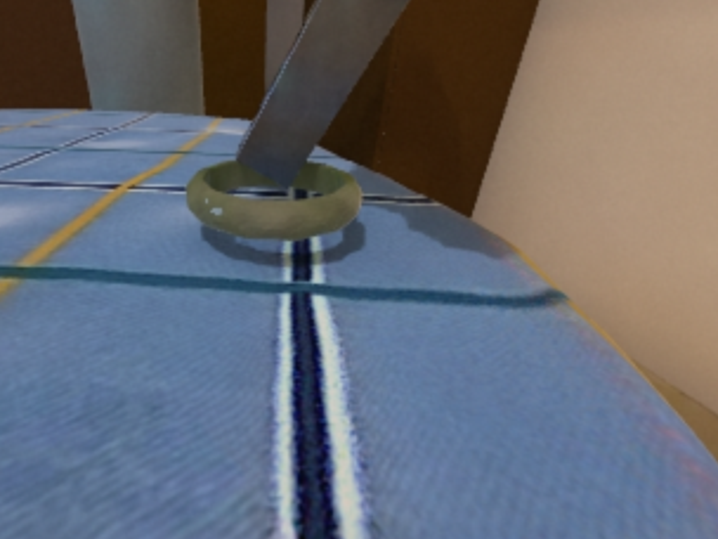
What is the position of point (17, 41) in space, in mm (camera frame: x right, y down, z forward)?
(-1182, -796, 902)

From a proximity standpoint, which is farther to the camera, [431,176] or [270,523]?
[431,176]

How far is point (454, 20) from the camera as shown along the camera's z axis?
92.1 centimetres

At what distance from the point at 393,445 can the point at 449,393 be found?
0.75 inches

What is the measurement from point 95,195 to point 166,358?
0.12m

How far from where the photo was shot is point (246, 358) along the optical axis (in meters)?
0.08

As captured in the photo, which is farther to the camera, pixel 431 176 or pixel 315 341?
pixel 431 176

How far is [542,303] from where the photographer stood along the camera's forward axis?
0.12 meters

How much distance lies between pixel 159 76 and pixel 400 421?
54.1cm

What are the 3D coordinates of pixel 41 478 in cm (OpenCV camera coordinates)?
(-5.1, 3.3, 4.8)

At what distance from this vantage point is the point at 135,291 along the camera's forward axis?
8.8 cm

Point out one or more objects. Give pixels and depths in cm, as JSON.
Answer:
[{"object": "green jade bangle", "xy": [246, 213], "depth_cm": 9.9}]

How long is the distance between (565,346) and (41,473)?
0.374 feet

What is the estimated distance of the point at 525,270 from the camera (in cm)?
13.7

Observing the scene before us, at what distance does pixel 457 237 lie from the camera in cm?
15.3

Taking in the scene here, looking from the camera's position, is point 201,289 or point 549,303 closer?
point 201,289

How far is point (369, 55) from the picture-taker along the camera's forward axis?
0.406 feet

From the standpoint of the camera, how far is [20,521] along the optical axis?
43 millimetres
